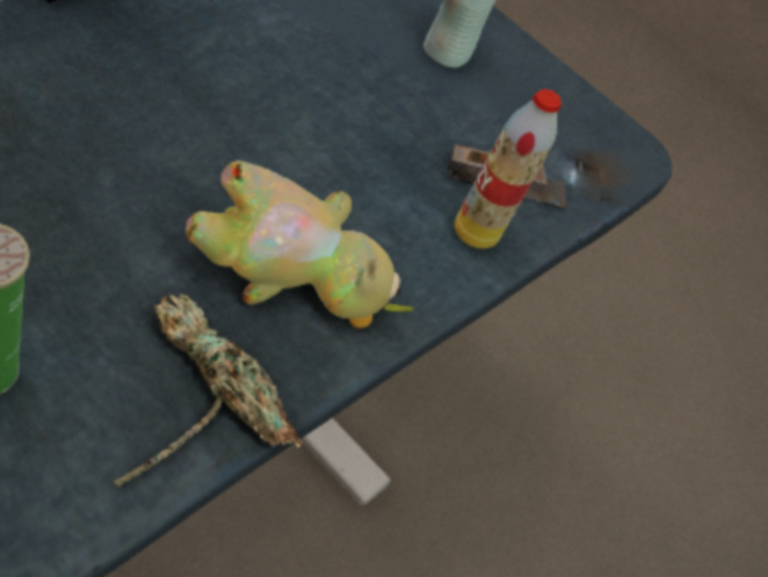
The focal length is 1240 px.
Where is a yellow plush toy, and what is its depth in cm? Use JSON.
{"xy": [296, 229], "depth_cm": 128.8}
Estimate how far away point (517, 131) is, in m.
1.302
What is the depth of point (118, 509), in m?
1.168
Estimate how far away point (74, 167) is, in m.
1.416
